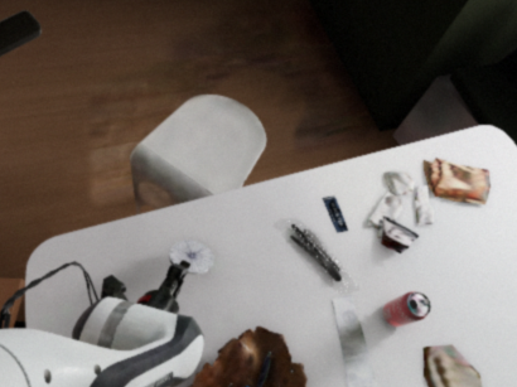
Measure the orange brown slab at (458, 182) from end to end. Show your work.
True size ≈ 20.9 cm
Edges: (424, 175), (488, 189)
Size in pixels = √((488 - 424)² + (189 - 175)²) = 66 px
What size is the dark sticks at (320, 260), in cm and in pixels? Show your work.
True size ≈ 25.5 cm
Edges: (284, 218), (348, 293)
Size in pixels = √((348 - 284)² + (293 - 218)²) = 99 px
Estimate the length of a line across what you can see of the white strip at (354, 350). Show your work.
True size ≈ 6.5 cm
Edges: (342, 354), (367, 347)
Size in pixels = √((367 - 342)² + (354 - 347)²) = 26 px
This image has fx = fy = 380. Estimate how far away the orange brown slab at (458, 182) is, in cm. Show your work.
Depth = focal length · true size / size in pixels = 380 · 20.9 / 66 = 120.3 cm
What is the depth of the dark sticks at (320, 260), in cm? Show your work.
Depth = focal length · true size / size in pixels = 380 · 25.5 / 99 = 97.9 cm
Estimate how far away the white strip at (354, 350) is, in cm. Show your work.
Depth = focal length · true size / size in pixels = 380 · 6.5 / 26 = 95.0 cm
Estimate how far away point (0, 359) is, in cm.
29.5
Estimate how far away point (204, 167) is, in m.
1.218
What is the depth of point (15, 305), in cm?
80.4
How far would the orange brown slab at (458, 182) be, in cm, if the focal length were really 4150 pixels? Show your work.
Depth = focal length · true size / size in pixels = 4150 · 20.9 / 66 = 1314.2 cm
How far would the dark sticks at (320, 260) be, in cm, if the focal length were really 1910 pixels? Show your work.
Depth = focal length · true size / size in pixels = 1910 · 25.5 / 99 = 492.0 cm
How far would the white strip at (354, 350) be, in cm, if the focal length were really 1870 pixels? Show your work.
Depth = focal length · true size / size in pixels = 1870 · 6.5 / 26 = 467.5 cm
